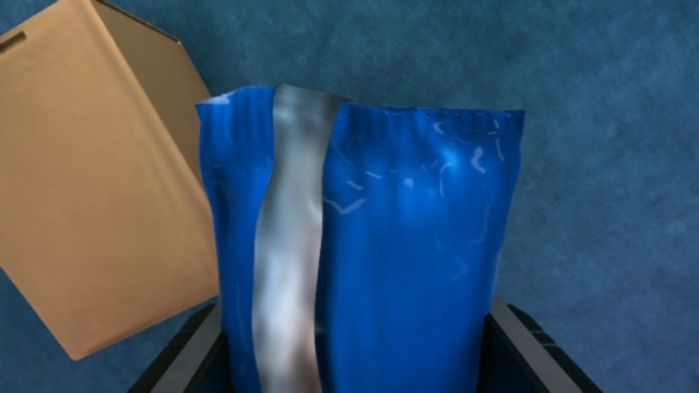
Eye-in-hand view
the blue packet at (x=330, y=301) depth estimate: 5.8 cm
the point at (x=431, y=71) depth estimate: 16.1 cm
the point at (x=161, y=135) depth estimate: 10.9 cm
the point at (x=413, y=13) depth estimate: 15.5 cm
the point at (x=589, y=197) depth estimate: 17.3 cm
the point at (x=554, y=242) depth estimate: 17.9 cm
